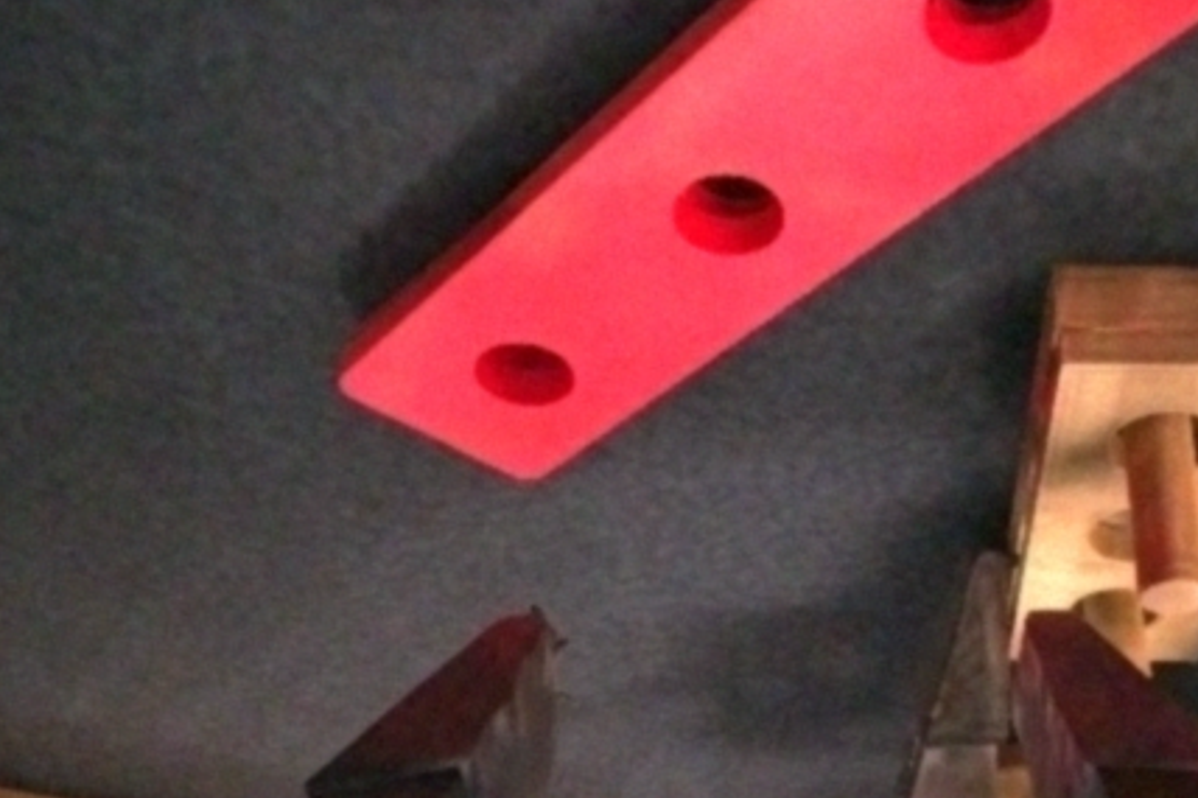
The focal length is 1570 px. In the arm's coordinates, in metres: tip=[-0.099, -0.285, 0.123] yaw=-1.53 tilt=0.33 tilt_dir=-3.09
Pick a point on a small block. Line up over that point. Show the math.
Small block: at (1093, 289)
Where the gripper would land: (796, 282)
Gap right in the image ≈ 0.034 m
Gap up in the image ≈ 0.005 m
Image right, in the arm's axes = (cos(yaw), sin(yaw)) = (cos(-1.53), sin(-1.53)) = (0.041, -0.999)
Image up, in the arm's axes = (-sin(yaw), cos(yaw)) = (0.999, 0.041)
Move = gap right × image right + gap up × image up = 0.034 × (0.041, -0.999) + 0.005 × (0.999, 0.041) = (0.006, -0.034) m
Target = tip + move = (-0.099, -0.285) + (0.006, -0.034) = (-0.093, -0.319) m
Length of the move = √(0.006² + (-0.034)²) = 0.035 m
Lined up before moving (within 0.02 m)? 0.035 ≥ 0.02, so no
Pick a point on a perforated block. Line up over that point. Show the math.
Perforated block: at (815, 46)
Where the gripper would land: (796, 282)
Gap right in the image ≈ 0.003 m
Gap up in the image ≈ 0.045 m
Image right, in the arm's axes = (cos(yaw), sin(yaw)) = (cos(-1.53), sin(-1.53)) = (0.041, -0.999)
Image up, in the arm's axes = (-sin(yaw), cos(yaw)) = (0.999, 0.041)
Move = gap right × image right + gap up × image up = 0.003 × (0.041, -0.999) + 0.045 × (0.999, 0.041) = (0.045, -0.001) m
Target = tip + move = (-0.099, -0.285) + (0.045, -0.001) = (-0.054, -0.286) m
Length of the move = √(0.045² + (-0.001)²) = 0.045 m
Lined up before moving (within 0.02 m)? 0.045 ≥ 0.02, so no
